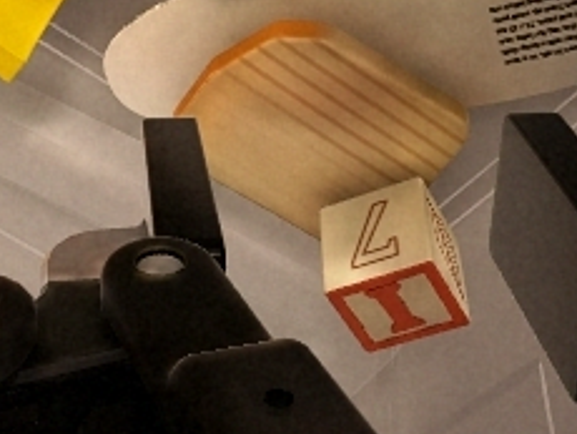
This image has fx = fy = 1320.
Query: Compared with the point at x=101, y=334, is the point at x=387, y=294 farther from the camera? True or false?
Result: true
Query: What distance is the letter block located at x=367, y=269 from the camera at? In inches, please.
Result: about 13.5 inches
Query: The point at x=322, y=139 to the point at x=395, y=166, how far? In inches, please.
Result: about 0.8 inches
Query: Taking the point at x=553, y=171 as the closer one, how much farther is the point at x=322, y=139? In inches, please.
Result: about 7.6 inches
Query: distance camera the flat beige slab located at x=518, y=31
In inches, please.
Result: about 13.0 inches
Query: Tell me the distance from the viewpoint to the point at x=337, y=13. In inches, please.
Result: about 13.1 inches
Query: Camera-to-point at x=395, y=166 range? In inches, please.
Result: about 14.0 inches
